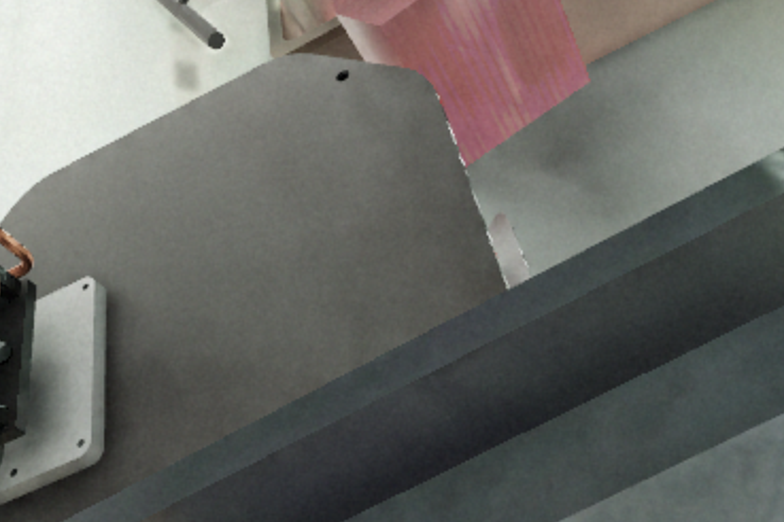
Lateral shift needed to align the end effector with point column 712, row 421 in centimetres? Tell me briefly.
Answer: Something like 7.8 centimeters to the right.
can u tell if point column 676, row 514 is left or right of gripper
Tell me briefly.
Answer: Right, as far as I can tell.
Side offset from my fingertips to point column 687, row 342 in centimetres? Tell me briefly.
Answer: Approximately 7.9 centimeters to the right.
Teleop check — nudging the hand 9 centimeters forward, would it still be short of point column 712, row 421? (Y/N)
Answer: Y
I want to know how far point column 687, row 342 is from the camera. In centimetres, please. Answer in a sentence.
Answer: I'd say 25.6 centimeters.
